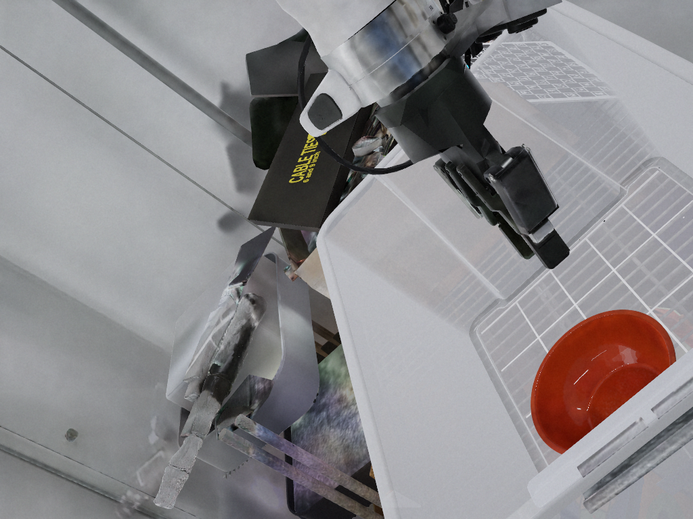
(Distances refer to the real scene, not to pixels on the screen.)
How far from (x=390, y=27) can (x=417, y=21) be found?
0.02 metres

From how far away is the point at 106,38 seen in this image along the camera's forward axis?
1.35 metres

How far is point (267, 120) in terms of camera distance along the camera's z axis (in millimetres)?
1366

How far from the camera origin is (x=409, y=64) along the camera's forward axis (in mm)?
508

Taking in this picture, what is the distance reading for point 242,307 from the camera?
4.656 feet

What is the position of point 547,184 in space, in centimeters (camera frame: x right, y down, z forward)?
(14.0, -5.2, 52.9)

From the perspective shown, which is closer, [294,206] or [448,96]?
[448,96]

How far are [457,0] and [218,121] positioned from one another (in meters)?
0.90

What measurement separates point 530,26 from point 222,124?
1.01 metres

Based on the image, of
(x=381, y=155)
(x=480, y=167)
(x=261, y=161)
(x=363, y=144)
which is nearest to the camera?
(x=480, y=167)

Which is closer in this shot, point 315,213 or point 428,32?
point 428,32

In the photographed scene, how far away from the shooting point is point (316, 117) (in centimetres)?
57.0

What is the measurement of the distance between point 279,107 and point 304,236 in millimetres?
285

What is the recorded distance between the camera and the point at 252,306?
1.42 m

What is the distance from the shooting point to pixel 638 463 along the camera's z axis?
43.8 cm

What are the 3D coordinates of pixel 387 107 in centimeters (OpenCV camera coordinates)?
(3.0, -11.1, 55.6)

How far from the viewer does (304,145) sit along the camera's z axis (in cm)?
110.8

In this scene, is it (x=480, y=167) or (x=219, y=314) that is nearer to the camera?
(x=480, y=167)

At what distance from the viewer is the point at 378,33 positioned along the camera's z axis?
0.50 meters

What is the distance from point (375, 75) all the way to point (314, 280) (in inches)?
20.80

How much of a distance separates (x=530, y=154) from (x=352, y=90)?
130 mm

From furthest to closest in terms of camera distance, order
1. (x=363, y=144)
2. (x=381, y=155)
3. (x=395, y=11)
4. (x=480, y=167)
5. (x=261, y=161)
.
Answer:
(x=261, y=161)
(x=381, y=155)
(x=363, y=144)
(x=480, y=167)
(x=395, y=11)

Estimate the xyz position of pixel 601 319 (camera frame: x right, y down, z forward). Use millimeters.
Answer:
(262, 62, 785)
